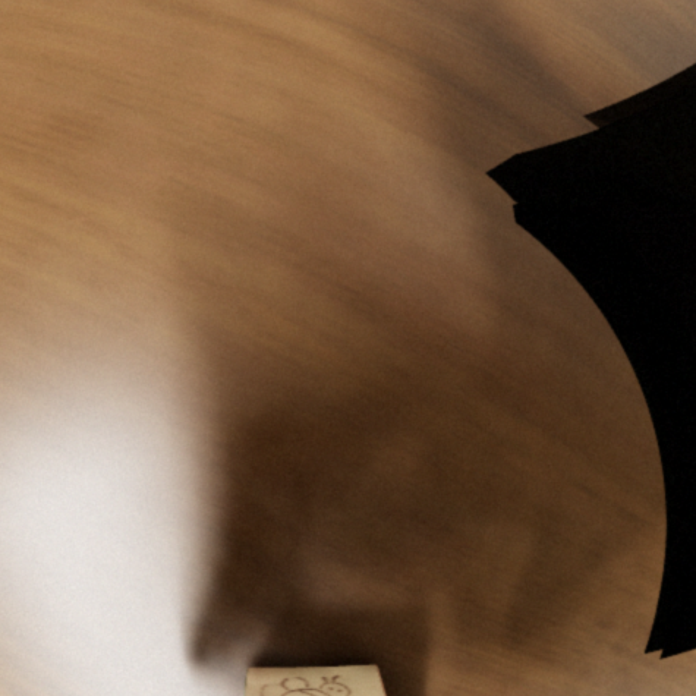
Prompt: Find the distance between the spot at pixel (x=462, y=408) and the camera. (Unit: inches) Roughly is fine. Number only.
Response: 4

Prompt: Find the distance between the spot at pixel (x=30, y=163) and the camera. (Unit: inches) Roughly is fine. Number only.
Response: 4

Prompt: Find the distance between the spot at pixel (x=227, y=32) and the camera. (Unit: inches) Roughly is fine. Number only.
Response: 4

